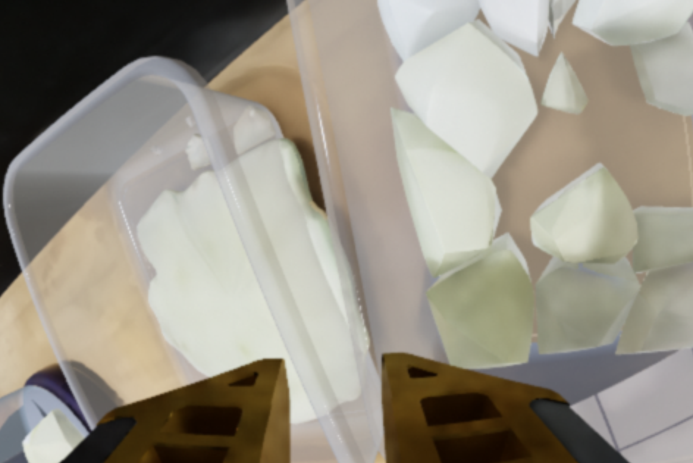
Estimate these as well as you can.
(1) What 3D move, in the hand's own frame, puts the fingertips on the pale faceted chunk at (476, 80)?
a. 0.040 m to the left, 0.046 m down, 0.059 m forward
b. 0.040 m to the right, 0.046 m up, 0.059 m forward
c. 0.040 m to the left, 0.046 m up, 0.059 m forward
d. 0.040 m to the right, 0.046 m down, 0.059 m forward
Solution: b. 0.040 m to the right, 0.046 m up, 0.059 m forward
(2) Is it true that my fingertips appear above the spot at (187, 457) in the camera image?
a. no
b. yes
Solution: b. yes
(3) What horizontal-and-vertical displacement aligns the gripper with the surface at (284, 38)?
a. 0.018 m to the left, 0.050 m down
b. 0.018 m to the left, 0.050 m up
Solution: b. 0.018 m to the left, 0.050 m up
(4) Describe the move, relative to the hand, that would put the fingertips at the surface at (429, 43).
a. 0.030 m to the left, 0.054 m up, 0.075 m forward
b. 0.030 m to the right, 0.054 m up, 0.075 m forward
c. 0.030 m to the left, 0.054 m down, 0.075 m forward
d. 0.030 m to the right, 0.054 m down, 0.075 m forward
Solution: b. 0.030 m to the right, 0.054 m up, 0.075 m forward
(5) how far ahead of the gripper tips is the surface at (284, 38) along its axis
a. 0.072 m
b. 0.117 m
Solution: b. 0.117 m
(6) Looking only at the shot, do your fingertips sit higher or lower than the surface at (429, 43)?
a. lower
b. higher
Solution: a. lower
